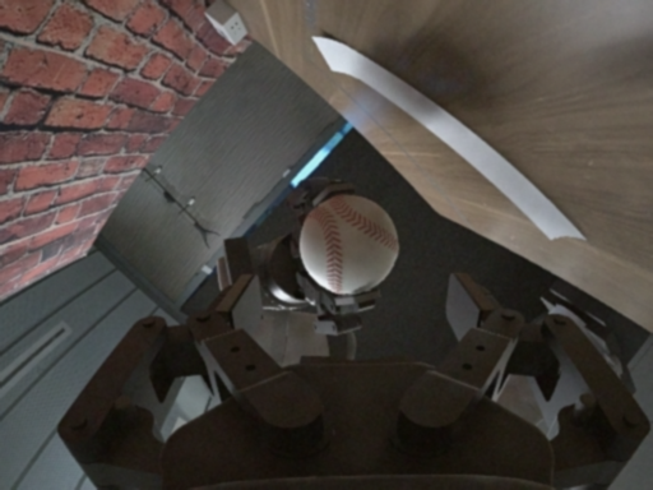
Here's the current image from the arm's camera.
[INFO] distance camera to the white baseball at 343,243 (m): 0.217
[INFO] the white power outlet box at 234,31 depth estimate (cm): 61.7
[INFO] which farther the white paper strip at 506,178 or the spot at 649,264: white paper strip at 506,178
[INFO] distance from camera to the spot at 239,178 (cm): 193.2
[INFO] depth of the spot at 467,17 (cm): 15.5
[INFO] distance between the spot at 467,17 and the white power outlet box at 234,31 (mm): 638
